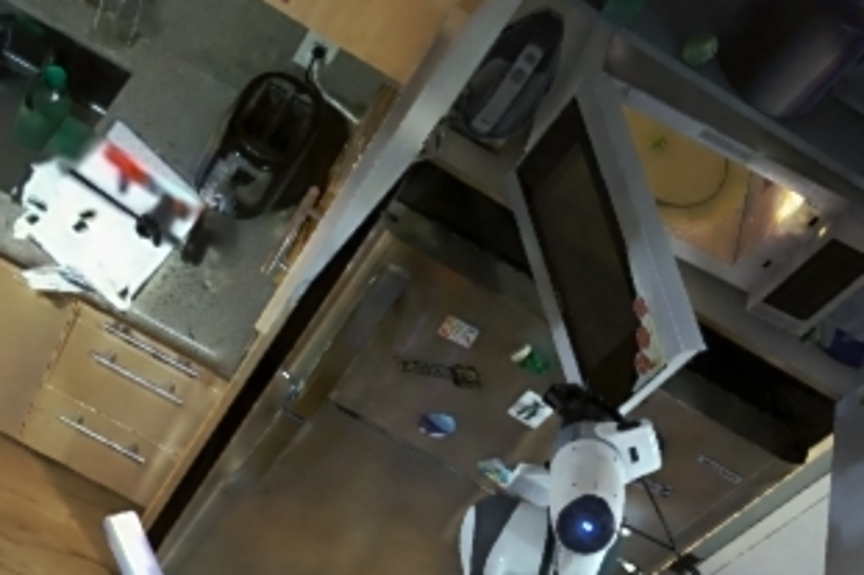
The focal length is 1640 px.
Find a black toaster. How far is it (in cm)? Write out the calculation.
Position in the image: (237, 190)
Edge pixels: (214, 210), (301, 80)
Size in pixels = √((301 − 214)² + (210 − 80)²) = 156 px
True size ≈ 31.0 cm
Depth = focal length × true size ÷ size in pixels = 1640 × 31.0 ÷ 156 = 325.9 cm
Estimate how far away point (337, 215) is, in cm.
192.4
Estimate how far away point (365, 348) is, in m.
2.64
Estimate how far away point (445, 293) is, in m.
2.46
